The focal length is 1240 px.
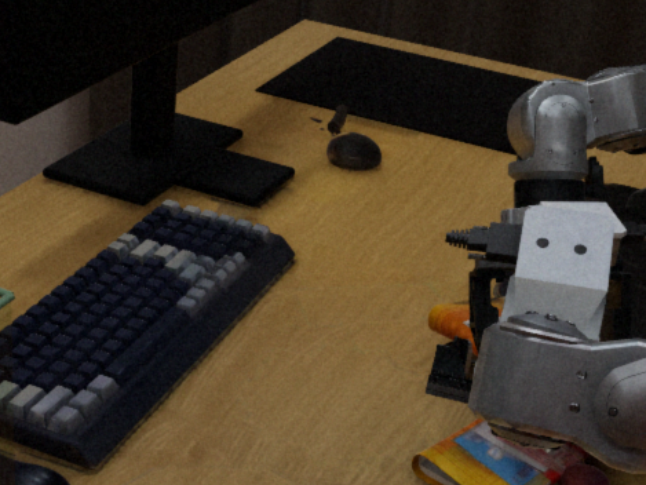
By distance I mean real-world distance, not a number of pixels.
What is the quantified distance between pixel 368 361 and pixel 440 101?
65.0cm

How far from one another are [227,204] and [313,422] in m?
0.389

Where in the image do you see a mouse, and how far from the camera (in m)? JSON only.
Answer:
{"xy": [342, 148], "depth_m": 1.418}

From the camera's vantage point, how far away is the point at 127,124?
144.6 cm

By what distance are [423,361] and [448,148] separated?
488mm

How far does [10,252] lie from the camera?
117.3cm

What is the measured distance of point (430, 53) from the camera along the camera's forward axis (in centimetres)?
182.4

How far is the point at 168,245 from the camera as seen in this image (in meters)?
1.151

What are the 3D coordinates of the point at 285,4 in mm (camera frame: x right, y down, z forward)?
(-70, -446, 2322)

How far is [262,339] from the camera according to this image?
108.1cm

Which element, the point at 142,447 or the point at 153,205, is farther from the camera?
the point at 153,205

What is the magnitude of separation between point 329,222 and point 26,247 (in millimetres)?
315

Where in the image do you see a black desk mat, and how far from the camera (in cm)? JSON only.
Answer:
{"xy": [415, 81], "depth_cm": 169.7}

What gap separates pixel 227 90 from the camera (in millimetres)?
1612

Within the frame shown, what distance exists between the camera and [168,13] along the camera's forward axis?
126.0cm

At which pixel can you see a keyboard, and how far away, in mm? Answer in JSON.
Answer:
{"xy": [143, 318], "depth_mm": 1037}

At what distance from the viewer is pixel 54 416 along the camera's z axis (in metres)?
0.900

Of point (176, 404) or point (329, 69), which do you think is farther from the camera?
point (329, 69)

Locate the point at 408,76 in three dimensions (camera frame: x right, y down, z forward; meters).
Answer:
(0.117, -0.228, 1.714)
